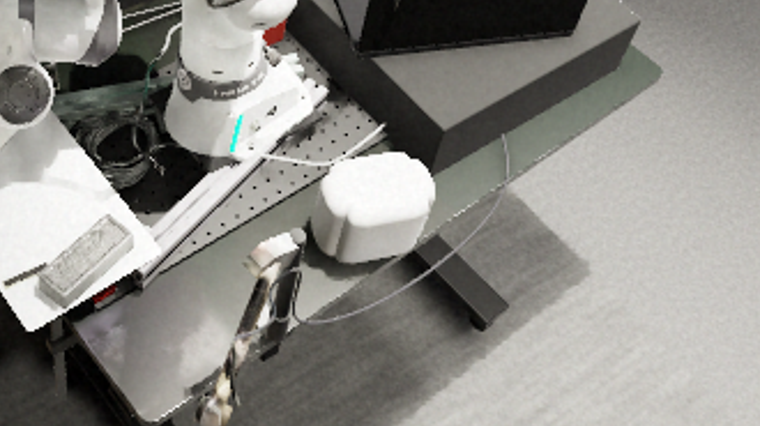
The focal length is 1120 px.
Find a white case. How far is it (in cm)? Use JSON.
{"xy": [351, 206], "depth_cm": 147.3}
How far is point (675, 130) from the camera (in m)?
2.821
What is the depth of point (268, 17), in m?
1.334
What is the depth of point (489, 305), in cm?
230.8
